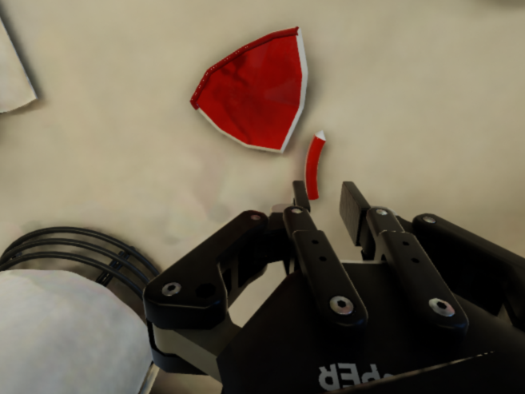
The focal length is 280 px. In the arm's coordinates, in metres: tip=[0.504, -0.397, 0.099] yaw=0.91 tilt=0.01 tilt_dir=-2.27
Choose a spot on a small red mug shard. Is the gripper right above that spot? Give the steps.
Small red mug shard: pixel (308, 171)
Going straight down, the gripper lands at: (312, 172)
Error right in the picture: about -0.002 m
Error up in the picture: about 0.000 m
Picture right, in the arm's axes = (cos(yaw), sin(yaw)) = (cos(0.91), sin(0.91)) = (0.614, 0.790)
Picture up, in the arm's axes = (-sin(yaw), cos(yaw)) = (-0.790, 0.614)
Move = error right * picture right + error up * picture up = -0.002 * (0.614, 0.790) + 0.000 * (-0.790, 0.614) = (-0.001, -0.002) m
Goal = tip + move = (0.504, -0.397) + (-0.001, -0.002) = (0.503, -0.399) m
Distance to move = sqrt((-0.001)^2 + (-0.002)^2) = 0.002 m
Lined up (within 0.02 m)? 0.002 < 0.02, so yes
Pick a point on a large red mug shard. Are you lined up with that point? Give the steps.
Large red mug shard: pixel (261, 111)
Going straight down, the gripper lands at: (312, 172)
Error right in the picture: about -0.040 m
Error up in the picture: about 0.043 m
Picture right, in the arm's axes = (cos(yaw), sin(yaw)) = (cos(0.91), sin(0.91)) = (0.614, 0.790)
Picture up, in the arm's axes = (-sin(yaw), cos(yaw)) = (-0.790, 0.614)
Move = error right * picture right + error up * picture up = -0.040 * (0.614, 0.790) + 0.043 * (-0.790, 0.614) = (-0.059, -0.005) m
Goal = tip + move = (0.504, -0.397) + (-0.059, -0.005) = (0.445, -0.402) m
Distance to move = sqrt((-0.059)^2 + (-0.005)^2) = 0.059 m
Lined up (within 0.02 m)? 0.059 >= 0.02, so no
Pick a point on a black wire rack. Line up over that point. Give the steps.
Black wire rack: pixel (12, 252)
Going straight down, the gripper lands at: (312, 172)
Error right in the picture: about -0.247 m
Error up in the picture: about -0.079 m
Picture right, in the arm's axes = (cos(yaw), sin(yaw)) = (cos(0.91), sin(0.91)) = (0.614, 0.790)
Picture up, in the arm's axes = (-sin(yaw), cos(yaw)) = (-0.790, 0.614)
Move = error right * picture right + error up * picture up = -0.247 * (0.614, 0.790) + (-0.079) * (-0.790, 0.614) = (-0.089, -0.244) m
Goal = tip + move = (0.504, -0.397) + (-0.089, -0.244) = (0.415, -0.641) m
Distance to move = sqrt((-0.089)^2 + (-0.244)^2) = 0.260 m
Already lined up (within 0.02 m)? 0.260 >= 0.02, so no
